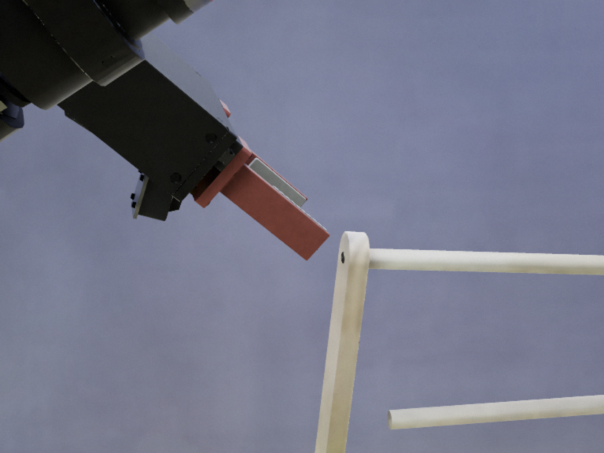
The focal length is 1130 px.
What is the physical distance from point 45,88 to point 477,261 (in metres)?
0.397

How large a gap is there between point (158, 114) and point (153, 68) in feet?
0.073

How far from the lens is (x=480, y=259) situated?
66.9 cm

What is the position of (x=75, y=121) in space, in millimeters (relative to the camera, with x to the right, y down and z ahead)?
(-120, -56, 600)

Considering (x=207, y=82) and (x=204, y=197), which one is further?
(x=207, y=82)

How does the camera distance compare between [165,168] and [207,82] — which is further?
[207,82]

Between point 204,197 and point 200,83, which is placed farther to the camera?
point 200,83

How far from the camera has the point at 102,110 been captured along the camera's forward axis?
54.2 centimetres

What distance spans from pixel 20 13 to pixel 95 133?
24.6 cm

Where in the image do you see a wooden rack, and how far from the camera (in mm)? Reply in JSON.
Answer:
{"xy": [347, 270], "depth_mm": 649}

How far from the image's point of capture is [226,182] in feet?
1.891

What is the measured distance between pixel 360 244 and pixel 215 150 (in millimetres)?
128

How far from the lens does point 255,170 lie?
668 millimetres

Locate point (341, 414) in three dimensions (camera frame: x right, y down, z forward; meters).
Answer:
(0.024, 0.112, 0.674)

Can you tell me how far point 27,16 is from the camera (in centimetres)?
30.1

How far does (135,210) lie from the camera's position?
0.619 metres

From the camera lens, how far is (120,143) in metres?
0.549

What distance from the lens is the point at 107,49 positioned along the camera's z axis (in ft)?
1.024
